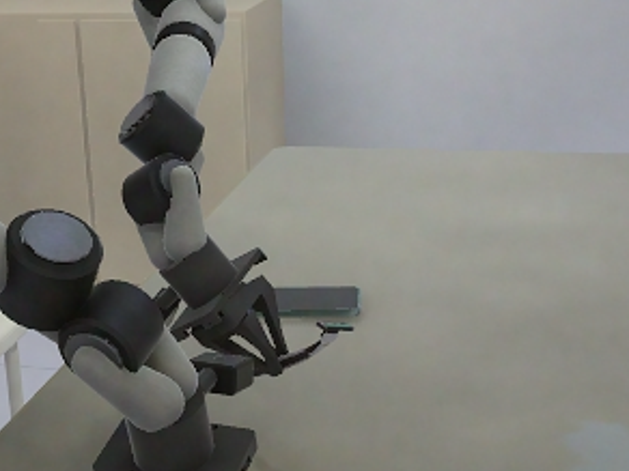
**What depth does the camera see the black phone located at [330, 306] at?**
Approx. 146.7 cm

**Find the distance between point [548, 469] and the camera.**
Approx. 110.9 cm

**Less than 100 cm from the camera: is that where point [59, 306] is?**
Yes

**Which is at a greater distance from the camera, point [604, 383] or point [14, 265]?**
Point [604, 383]

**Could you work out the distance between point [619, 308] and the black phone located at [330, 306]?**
Approx. 32.7 cm

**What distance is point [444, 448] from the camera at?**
Approx. 114.8 cm

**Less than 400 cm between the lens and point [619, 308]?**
Yes

